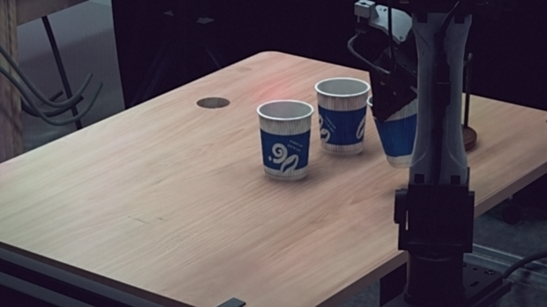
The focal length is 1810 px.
Input: How far is the brown round cup holder at pixel (x=468, y=143) from where the picture was taken in centimetres?
Output: 249 centimeters.
Input: Range to the paper cup at pixel (x=347, y=114) in centimetres?
Output: 246 centimeters.
Input: how far between the paper cup at pixel (x=347, y=114) and the brown round cup holder at pixel (x=468, y=143)
Measure in centimetres.
Output: 18 centimeters.
Input: How far away does the spot at (x=320, y=13) sit from the point where this was shot in centimetres?
Output: 397 centimeters.
